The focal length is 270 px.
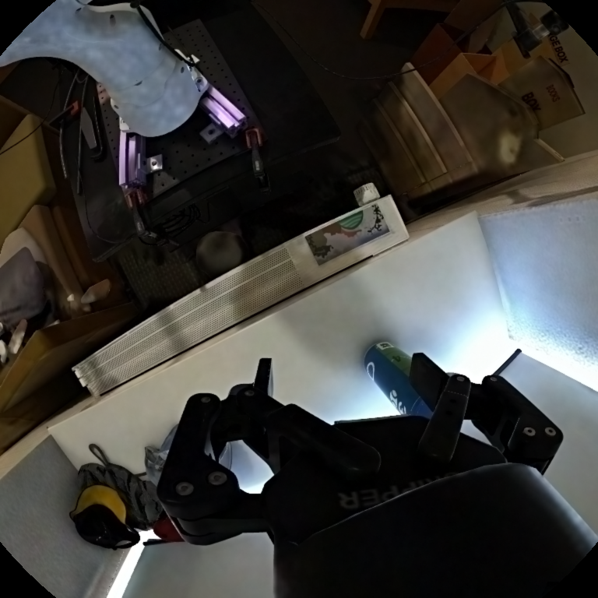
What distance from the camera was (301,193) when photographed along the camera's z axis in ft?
3.87

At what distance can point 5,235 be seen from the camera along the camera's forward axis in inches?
27.08

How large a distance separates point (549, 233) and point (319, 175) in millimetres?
1054

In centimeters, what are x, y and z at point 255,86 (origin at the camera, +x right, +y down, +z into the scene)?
(-9.2, -44.2, 42.4)

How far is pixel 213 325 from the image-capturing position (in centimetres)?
61.6

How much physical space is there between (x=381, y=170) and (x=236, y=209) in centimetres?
75.4

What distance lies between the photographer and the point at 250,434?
0.10 meters

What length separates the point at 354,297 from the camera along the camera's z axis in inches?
18.09

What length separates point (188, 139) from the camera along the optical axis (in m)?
0.42

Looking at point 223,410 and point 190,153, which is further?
point 190,153

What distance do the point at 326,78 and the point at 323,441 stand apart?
1626 mm

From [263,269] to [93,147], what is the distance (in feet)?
1.67

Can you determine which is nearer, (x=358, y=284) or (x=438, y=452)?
(x=438, y=452)

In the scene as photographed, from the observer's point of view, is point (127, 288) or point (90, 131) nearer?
point (90, 131)

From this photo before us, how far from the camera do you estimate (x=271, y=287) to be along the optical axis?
0.61 meters

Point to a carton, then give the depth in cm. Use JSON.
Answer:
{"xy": [490, 145], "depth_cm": 57.6}

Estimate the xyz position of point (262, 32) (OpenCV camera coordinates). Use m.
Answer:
(-0.086, -0.632, 0.397)

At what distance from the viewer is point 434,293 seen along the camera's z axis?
47.2 centimetres
